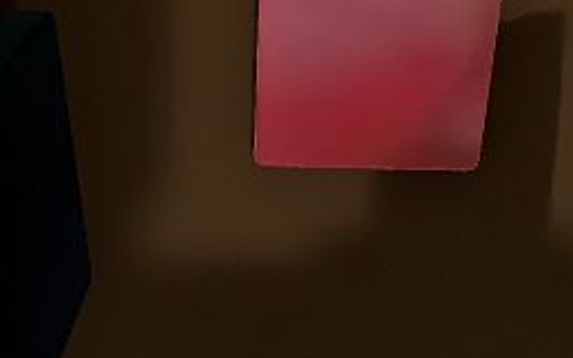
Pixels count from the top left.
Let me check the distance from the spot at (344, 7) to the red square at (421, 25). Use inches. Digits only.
0.3

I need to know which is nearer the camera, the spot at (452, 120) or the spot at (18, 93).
spot at (18, 93)

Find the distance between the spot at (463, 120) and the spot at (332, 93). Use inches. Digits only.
0.5

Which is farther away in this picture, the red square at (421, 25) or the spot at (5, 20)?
red square at (421, 25)

